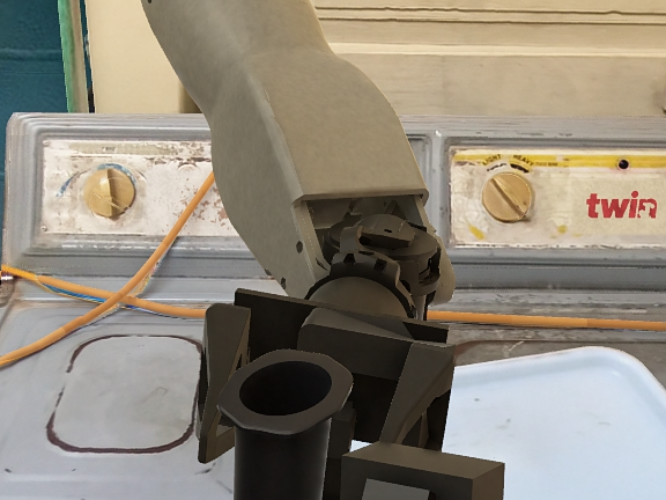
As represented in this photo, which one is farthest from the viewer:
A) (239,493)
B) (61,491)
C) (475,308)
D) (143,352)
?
(475,308)

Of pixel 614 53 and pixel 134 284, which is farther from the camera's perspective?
pixel 614 53

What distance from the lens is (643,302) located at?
1257 mm

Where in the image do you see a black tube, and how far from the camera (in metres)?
[293,462], 0.440 metres

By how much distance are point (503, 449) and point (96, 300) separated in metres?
0.461

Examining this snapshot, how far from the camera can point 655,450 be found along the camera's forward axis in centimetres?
101.6

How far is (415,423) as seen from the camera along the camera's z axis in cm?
55.2

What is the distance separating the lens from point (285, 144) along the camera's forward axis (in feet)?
2.318

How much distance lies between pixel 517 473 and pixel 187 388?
304 mm

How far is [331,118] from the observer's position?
73.1 centimetres

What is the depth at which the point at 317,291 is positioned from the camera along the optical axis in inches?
25.20

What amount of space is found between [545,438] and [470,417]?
0.066 m

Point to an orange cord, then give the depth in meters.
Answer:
(37, 345), 1.160 meters

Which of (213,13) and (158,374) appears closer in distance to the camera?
(213,13)

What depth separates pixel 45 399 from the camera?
1.090 m

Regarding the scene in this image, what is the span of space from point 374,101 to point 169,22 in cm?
15.5

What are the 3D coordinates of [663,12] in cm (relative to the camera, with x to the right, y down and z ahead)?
(37.3, -26.9, 140.5)

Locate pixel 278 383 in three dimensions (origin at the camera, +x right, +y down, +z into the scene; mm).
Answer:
(-20, 49, 462)

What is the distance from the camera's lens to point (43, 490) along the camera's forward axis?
98.4 centimetres
